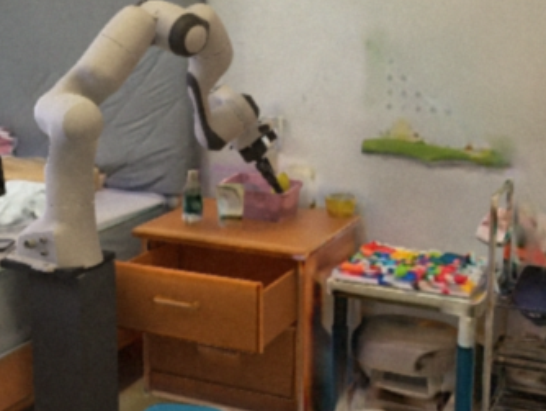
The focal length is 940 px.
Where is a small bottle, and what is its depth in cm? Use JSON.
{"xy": [195, 216], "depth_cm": 257.3}
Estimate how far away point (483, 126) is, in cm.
253.7
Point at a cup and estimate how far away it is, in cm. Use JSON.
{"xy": [229, 208], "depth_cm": 255.2}
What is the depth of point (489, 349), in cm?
235.8
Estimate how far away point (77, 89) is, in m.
2.130
